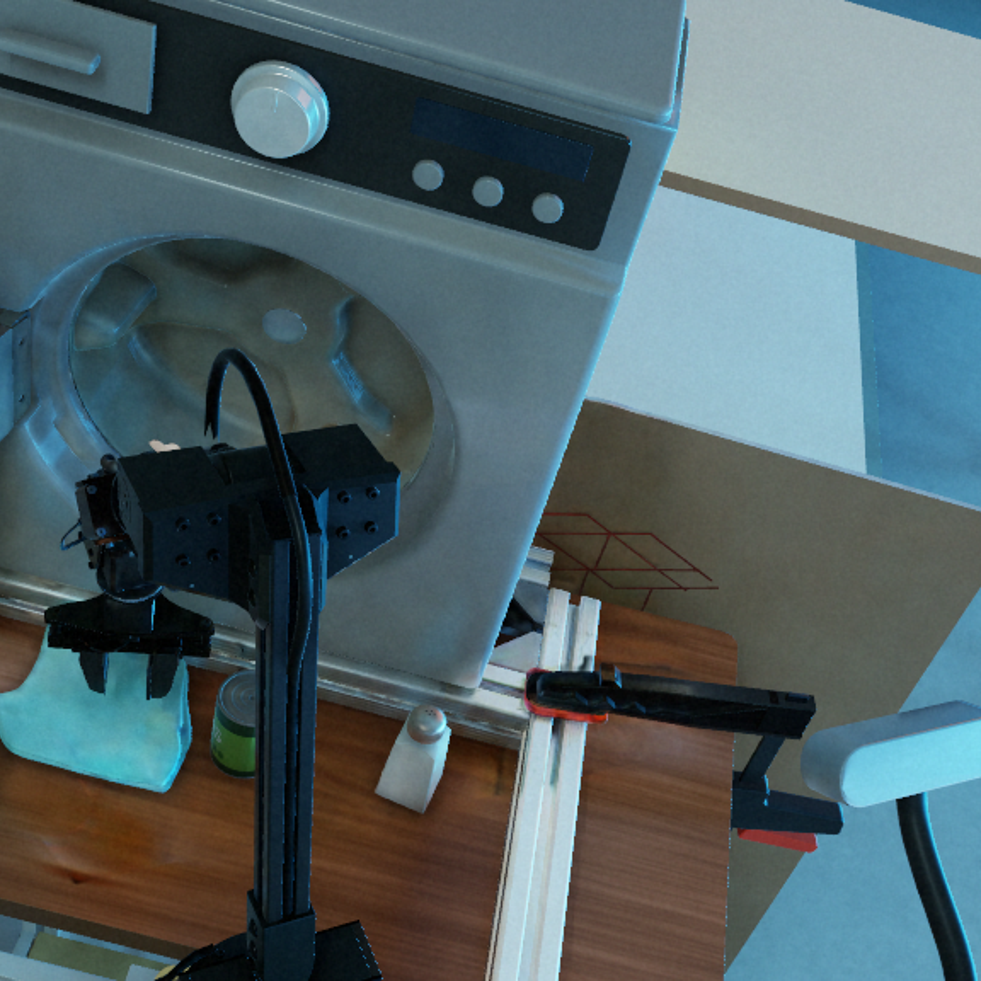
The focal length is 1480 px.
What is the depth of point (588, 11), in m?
0.784
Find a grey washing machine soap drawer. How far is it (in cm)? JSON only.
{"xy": [77, 63], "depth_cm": 73.3}
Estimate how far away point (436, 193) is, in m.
0.773
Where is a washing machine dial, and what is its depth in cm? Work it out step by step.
Position in the image: (275, 120)
Opposite edges: (280, 61), (280, 158)
Apparent size = 158 - 61 = 97 px
Actual size ≈ 4.7 cm
Distance = focal length × actual size / apparent size = 1480 × 4.7 / 97 = 71.7 cm
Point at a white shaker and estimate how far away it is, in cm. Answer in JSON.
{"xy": [419, 746], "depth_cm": 94.8}
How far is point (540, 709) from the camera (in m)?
1.013
